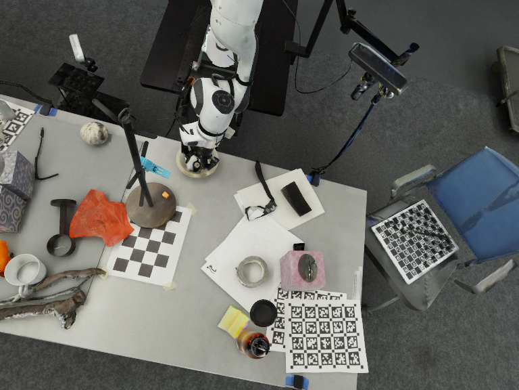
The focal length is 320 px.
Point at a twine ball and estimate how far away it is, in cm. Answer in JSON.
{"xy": [90, 132], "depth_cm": 111.4}
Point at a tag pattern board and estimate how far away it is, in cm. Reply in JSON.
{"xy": [420, 249], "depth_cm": 153.4}
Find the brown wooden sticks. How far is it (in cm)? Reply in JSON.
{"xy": [61, 312], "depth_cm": 92.0}
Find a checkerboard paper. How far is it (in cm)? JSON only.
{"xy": [144, 255], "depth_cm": 106.1}
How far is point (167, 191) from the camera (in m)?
1.145
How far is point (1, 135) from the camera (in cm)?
110.2
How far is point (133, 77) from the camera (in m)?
2.205
